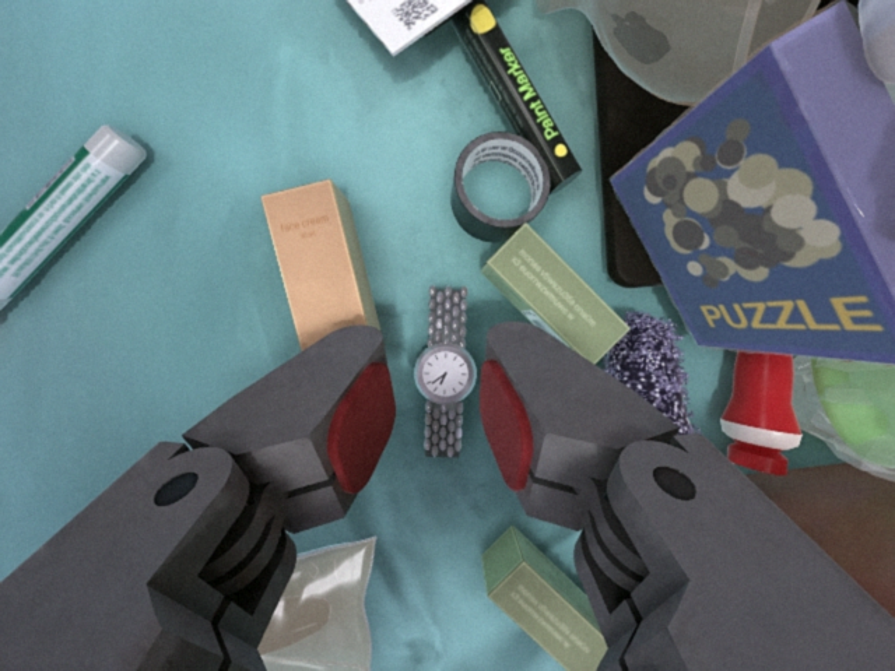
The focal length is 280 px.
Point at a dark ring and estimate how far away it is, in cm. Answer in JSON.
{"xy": [492, 144], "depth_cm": 11.4}
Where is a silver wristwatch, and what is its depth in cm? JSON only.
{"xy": [448, 358], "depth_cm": 12.0}
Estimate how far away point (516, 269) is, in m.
0.106
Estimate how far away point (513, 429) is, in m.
0.067
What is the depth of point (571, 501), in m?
0.066
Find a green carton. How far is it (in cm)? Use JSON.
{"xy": [590, 320], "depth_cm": 10.7}
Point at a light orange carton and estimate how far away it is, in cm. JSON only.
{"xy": [318, 255], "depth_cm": 10.7}
